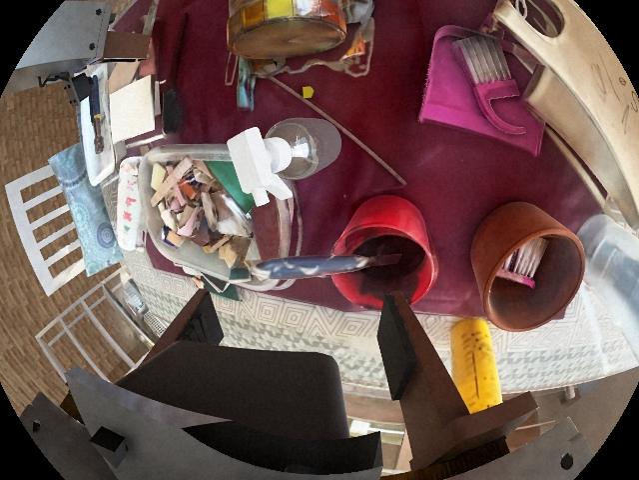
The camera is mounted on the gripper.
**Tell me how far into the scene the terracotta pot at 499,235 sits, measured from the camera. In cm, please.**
approximately 18.7 cm

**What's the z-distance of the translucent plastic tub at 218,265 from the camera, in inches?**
approximately 13.8 in

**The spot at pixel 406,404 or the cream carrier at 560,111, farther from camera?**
the cream carrier at 560,111

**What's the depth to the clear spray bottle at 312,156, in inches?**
approximately 7.4 in

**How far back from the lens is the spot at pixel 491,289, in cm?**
approximately 23.9 cm

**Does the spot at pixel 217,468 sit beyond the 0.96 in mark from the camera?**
no

